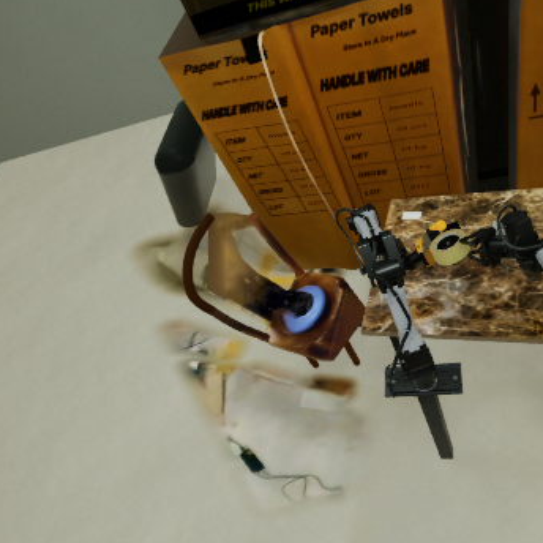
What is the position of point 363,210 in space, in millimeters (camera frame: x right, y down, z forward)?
(278, -172, 1297)

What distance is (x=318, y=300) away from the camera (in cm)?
201.0

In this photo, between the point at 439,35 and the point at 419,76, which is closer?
the point at 439,35

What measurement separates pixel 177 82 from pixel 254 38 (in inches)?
16.76

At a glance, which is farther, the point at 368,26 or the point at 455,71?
the point at 455,71

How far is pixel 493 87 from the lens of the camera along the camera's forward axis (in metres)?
2.21

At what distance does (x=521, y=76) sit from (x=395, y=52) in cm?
42.0

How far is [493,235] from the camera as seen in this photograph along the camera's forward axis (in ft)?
3.97

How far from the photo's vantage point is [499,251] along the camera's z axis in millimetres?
1177

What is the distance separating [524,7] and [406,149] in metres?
0.60

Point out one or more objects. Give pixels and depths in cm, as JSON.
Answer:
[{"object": "brown chair", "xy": [239, 288], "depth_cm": 214.6}]

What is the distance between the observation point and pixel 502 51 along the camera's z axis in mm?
2079

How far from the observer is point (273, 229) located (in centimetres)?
249.8

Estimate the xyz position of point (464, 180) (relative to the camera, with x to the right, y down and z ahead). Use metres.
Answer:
(0.889, -0.409, 2.012)

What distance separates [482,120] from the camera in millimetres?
2342

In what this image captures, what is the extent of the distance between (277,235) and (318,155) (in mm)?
634

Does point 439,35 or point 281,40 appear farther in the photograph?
point 281,40

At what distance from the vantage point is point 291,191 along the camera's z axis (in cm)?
221.1
